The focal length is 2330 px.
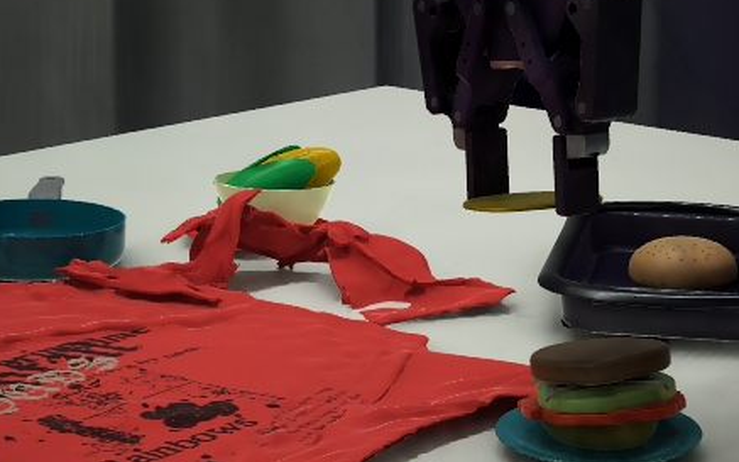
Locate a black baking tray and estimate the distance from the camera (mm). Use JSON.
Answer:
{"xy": [601, 303], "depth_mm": 1326}

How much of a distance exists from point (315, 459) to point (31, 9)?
95.4 cm

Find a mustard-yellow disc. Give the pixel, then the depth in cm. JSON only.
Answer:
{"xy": [498, 207], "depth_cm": 107.3}

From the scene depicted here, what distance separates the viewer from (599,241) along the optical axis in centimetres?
153.3

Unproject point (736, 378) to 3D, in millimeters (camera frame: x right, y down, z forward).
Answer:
(199, 80, 1260)

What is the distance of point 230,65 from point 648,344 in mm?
1097

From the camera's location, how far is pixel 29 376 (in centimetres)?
122.7

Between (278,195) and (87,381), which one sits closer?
(87,381)

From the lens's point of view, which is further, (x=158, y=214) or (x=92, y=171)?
(x=92, y=171)

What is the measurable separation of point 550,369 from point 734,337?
0.799ft

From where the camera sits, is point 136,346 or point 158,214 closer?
point 136,346

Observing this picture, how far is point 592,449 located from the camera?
1.132 metres

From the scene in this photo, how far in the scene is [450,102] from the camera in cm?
112.8

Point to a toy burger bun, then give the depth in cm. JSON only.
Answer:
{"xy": [689, 258], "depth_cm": 143.5}

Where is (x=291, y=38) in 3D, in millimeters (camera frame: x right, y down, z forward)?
(-74, -184, 2231)

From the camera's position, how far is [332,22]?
2.268m

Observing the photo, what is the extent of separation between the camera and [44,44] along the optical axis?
196.9cm

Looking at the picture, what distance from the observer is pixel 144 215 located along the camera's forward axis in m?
1.626

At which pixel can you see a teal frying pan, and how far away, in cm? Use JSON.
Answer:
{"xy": [5, 244], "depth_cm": 142.6}

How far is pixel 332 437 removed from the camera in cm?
111.7

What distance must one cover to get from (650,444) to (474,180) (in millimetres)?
157
